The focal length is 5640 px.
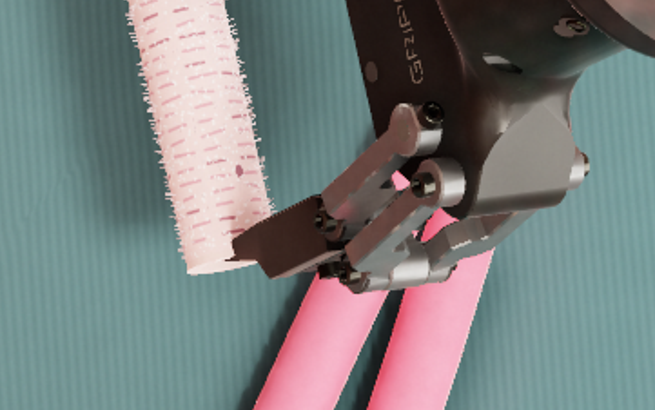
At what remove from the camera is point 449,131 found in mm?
1153

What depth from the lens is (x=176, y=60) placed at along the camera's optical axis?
124.5cm

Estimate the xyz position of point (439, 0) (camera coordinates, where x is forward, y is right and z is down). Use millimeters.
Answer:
(1131, 23, -41)

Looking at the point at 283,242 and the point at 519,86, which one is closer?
the point at 519,86

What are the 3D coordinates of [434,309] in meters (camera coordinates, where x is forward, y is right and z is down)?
(1.296, 0.025, 0.024)

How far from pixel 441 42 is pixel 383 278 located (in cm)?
6.2

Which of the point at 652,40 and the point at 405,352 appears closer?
the point at 652,40

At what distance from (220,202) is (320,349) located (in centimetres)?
6.7

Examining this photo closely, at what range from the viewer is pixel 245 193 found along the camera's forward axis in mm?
1242

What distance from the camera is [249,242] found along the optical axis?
1228mm

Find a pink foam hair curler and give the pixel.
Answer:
(351, 316)

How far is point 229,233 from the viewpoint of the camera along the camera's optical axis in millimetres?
1239

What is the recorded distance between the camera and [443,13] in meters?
1.13

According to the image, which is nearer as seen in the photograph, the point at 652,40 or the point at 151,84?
the point at 652,40

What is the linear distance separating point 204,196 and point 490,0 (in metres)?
0.14

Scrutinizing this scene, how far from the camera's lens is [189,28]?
49.04 inches

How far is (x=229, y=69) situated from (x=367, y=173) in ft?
0.29

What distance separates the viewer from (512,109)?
3.752 ft
